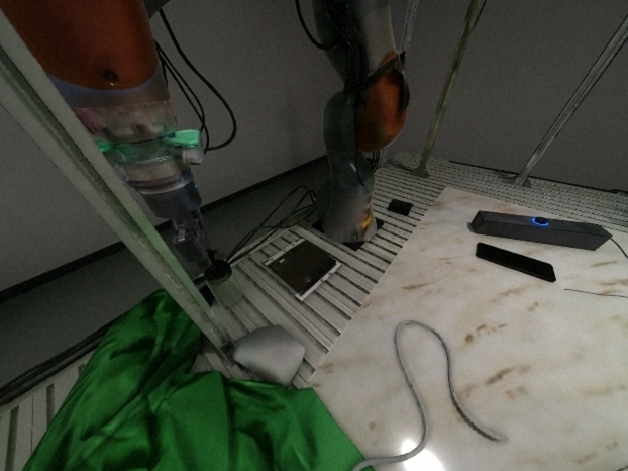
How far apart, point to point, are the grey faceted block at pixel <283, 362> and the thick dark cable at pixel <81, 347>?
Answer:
450 mm or so.
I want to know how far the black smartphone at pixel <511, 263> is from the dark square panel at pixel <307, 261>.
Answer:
The distance is about 579 mm.
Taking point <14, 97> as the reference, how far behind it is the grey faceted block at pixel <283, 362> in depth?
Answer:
Depth difference is 252 mm.
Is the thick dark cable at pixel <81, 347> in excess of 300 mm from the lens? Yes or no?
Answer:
yes
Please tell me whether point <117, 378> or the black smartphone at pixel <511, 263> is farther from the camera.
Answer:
The black smartphone at pixel <511, 263> is farther.
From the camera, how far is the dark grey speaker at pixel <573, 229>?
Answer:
583 mm, roughly.
